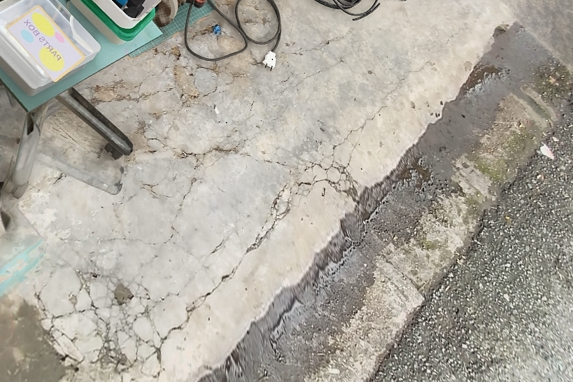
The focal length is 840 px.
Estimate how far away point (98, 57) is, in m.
1.986
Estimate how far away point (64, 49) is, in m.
1.853
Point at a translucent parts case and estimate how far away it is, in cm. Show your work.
Position in the image: (30, 37)
Edge pixels: (11, 59), (65, 8)
Size in the image = √((65 − 11)² + (59 − 8)²) = 74 px
Physical size ≈ 17.2 cm
Depth = focal length × physical size / size in the image = 840 × 17.2 / 74 = 195.2 cm
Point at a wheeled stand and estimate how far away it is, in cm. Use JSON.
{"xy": [33, 114], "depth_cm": 214.1}
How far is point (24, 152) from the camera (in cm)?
211.1
